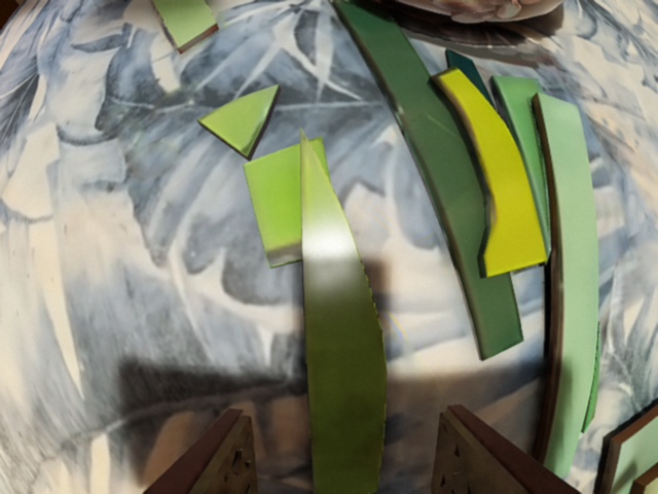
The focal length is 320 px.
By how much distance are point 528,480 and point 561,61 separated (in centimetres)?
17.3

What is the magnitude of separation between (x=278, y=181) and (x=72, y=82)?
13.5cm

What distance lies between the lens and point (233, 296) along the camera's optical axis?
0.308 feet

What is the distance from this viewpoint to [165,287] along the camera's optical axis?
0.09 m

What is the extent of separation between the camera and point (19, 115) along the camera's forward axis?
11.0cm

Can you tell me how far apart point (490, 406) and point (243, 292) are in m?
0.09

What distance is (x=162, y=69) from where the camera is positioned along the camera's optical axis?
10.9 cm

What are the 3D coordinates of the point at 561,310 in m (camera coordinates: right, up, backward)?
(0.076, -0.021, -0.083)

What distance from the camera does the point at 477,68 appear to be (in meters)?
0.11

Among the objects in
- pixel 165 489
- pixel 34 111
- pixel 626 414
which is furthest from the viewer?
pixel 34 111

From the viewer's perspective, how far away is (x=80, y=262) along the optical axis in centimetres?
9.6

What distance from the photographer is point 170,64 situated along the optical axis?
10.9 cm

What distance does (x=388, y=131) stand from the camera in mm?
102

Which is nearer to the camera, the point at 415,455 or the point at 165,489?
the point at 165,489

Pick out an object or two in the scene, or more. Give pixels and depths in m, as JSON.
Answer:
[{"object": "green long curved strip", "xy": [340, 312], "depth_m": 0.085}, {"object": "dark green tile strip", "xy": [376, 32], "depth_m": 0.105}, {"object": "mint tile strip", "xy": [565, 136], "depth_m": 0.091}, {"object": "light green tile strip", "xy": [182, 16], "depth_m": 0.108}, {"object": "yellow-green tile strip", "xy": [508, 241], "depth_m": 0.087}]

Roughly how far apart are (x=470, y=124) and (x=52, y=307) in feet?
0.56

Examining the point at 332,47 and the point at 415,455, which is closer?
the point at 415,455

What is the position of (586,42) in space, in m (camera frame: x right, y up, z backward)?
(0.149, 0.118, -0.113)
